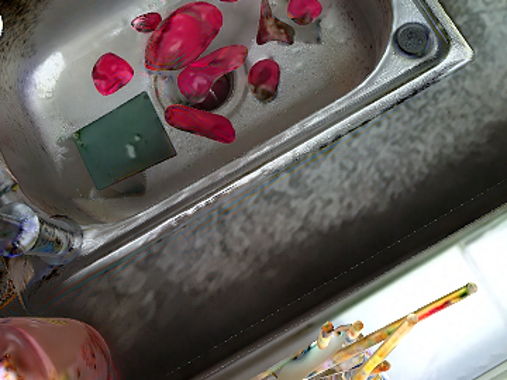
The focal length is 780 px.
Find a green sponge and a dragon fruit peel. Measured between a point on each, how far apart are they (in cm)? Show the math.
Green sponge: pixel (126, 144), depth ≈ 90.8 cm
Dragon fruit peel: pixel (148, 19), depth ≈ 94.8 cm
Gap in the image plane ≈ 15.2 cm
Depth gap = 94.8 - 90.8 = 4.0 cm
Straight-line distance = √(gap in the image plane² + depth gap²) = √(15.2² + 4.0²) = 15.7 cm
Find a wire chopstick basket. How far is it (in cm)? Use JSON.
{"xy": [373, 368], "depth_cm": 38.3}
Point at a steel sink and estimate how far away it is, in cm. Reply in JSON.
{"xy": [17, 114], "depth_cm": 88.0}
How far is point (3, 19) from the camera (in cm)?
85.8
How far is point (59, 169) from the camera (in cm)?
90.0
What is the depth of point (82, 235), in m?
0.73
